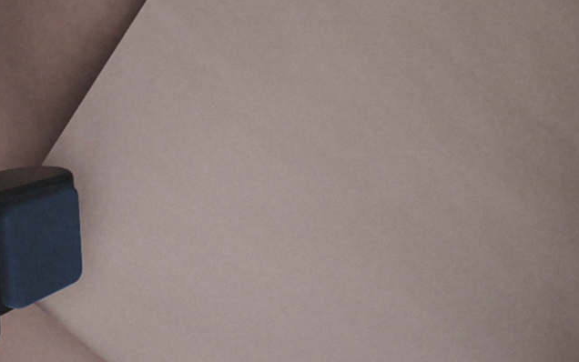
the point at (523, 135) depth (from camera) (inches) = 4.8
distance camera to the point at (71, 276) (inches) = 5.0
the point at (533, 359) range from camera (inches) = 5.2
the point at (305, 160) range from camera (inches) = 5.2
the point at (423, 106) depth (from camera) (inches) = 4.9
